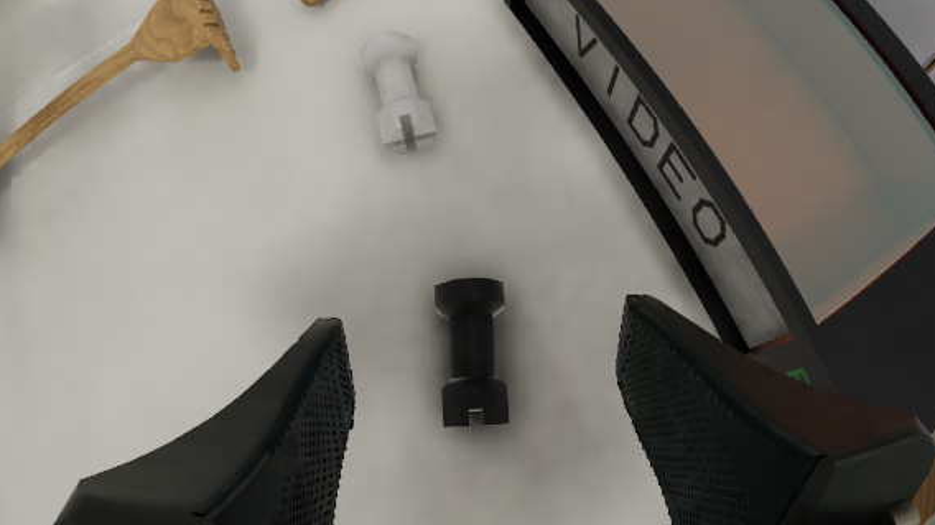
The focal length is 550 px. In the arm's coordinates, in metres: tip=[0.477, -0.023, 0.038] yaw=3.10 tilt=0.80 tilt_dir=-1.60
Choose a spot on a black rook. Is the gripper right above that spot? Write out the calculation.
Black rook: at (476, 320)
Spot straight below the gripper: (484, 369)
Gap right in the picture ≈ -0.002 m
Gap up in the picture ≈ 0.015 m
Picture right, in the arm's axes = (cos(yaw), sin(yaw)) = (cos(3.10), sin(3.10)) = (-0.999, 0.042)
Picture up, in the arm's axes = (-sin(yaw), cos(yaw)) = (-0.042, -0.999)
Move = gap right × picture right + gap up × picture up = -0.002 × (-0.999, 0.042) + 0.015 × (-0.042, -0.999) = (0.001, -0.015) m
Goal = tip + move = (0.477, -0.023) + (0.001, -0.015) = (0.478, -0.038) m
Length of the move = √(0.001² + (-0.015)²) = 0.015 m
Lined up (within 0.02 m)? 0.015 < 0.02, so yes
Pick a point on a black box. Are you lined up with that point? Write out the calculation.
Black box: at (761, 204)
Spot straight below the gripper: (484, 369)
Gap right in the picture ≈ 0.086 m
Gap up in the picture ≈ 0.036 m
Picture right, in the arm's axes = (cos(yaw), sin(yaw)) = (cos(3.10), sin(3.10)) = (-0.999, 0.042)
Picture up, in the arm's axes = (-sin(yaw), cos(yaw)) = (-0.042, -0.999)
Move = gap right × picture right + gap up × picture up = 0.086 × (-0.999, 0.042) + 0.036 × (-0.042, -0.999) = (-0.087, -0.032) m
Goal = tip + move = (0.477, -0.023) + (-0.087, -0.032) = (0.390, -0.055) m
Length of the move = √((-0.087)² + (-0.032)²) = 0.093 m
Lined up (within 0.02 m)? 0.093 ≥ 0.02, so no
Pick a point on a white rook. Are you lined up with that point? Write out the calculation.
White rook: at (395, 91)
Spot straight below the gripper: (484, 369)
Gap right in the picture ≈ -0.026 m
Gap up in the picture ≈ 0.102 m
Picture right, in the arm's axes = (cos(yaw), sin(yaw)) = (cos(3.10), sin(3.10)) = (-0.999, 0.042)
Picture up, in the arm's axes = (-sin(yaw), cos(yaw)) = (-0.042, -0.999)
Move = gap right × picture right + gap up × picture up = -0.026 × (-0.999, 0.042) + 0.102 × (-0.042, -0.999) = (0.022, -0.103) m
Goal = tip + move = (0.477, -0.023) + (0.022, -0.103) = (0.499, -0.126) m
Length of the move = √(0.022² + (-0.103)²) = 0.105 m
Lined up (within 0.02 m)? 0.105 ≥ 0.02, so no
